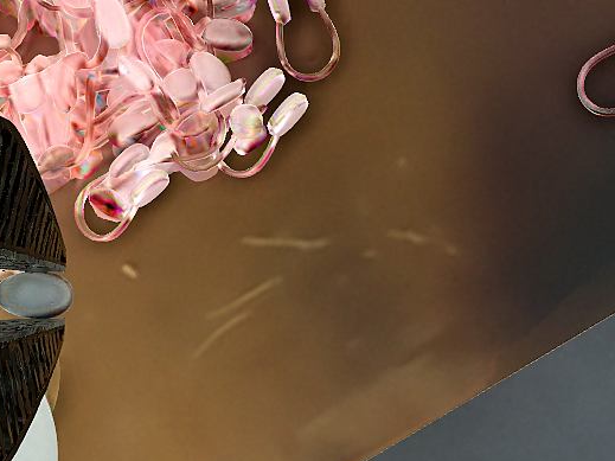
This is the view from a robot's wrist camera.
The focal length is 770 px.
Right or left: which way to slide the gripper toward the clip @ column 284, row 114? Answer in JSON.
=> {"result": "right"}
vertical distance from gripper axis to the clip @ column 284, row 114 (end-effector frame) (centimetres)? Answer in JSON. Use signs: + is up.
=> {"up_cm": 6.2}
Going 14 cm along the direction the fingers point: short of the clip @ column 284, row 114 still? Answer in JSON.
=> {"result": false}
